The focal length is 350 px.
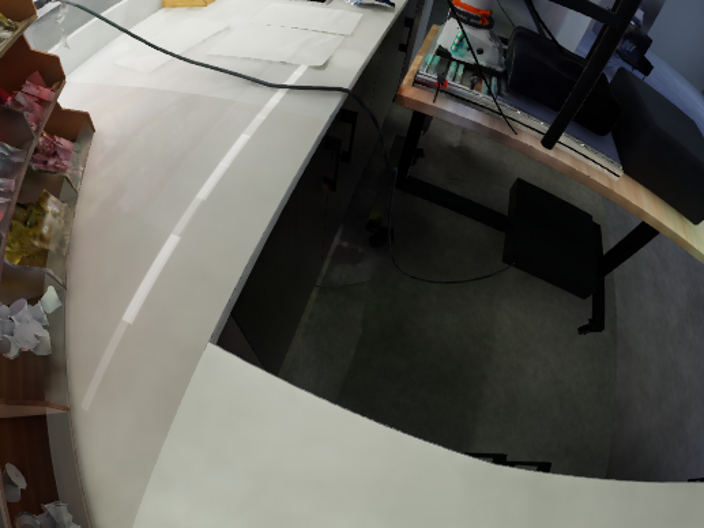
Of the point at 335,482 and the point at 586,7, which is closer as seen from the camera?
the point at 335,482

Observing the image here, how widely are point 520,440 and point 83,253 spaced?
147.3 cm

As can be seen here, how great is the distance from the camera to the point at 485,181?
174.4 cm

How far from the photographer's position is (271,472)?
0.986 feet

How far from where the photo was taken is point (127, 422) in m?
0.297

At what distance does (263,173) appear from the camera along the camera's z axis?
0.479 meters

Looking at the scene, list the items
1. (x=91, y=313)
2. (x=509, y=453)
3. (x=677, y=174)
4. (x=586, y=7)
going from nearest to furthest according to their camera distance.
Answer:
(x=91, y=313) → (x=586, y=7) → (x=677, y=174) → (x=509, y=453)

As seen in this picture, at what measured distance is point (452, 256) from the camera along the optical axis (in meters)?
1.486

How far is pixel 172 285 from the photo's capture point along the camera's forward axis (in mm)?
382

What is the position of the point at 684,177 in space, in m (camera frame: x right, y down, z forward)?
(0.985, -0.255, 0.661)

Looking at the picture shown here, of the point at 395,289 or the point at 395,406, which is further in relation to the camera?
the point at 395,289

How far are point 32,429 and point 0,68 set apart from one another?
56.0 cm

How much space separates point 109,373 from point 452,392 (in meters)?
1.162

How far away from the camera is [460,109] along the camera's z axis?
0.786 m

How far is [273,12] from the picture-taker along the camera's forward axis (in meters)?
0.771

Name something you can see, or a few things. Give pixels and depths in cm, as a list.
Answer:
- white paper sheet [313,19]: 76.1 cm

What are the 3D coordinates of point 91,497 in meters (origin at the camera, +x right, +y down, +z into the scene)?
(-0.289, 0.265, 0.245)

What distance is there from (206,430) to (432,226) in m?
1.388
